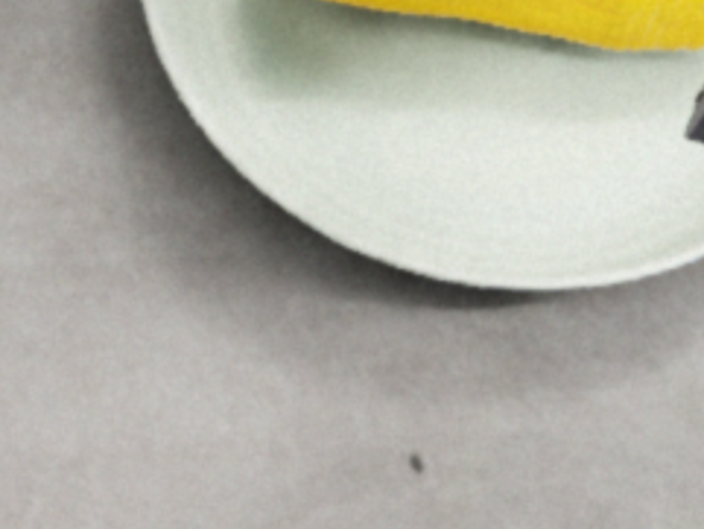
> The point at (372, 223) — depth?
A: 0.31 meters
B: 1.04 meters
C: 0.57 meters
C
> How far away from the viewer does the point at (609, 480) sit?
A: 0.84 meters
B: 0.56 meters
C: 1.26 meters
B
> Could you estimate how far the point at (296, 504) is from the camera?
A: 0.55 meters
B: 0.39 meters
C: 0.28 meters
A
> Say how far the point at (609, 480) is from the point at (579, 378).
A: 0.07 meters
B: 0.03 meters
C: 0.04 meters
B
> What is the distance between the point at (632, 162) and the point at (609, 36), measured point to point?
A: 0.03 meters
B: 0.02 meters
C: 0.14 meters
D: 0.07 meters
A
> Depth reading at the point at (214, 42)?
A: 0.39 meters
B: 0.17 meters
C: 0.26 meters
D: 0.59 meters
D
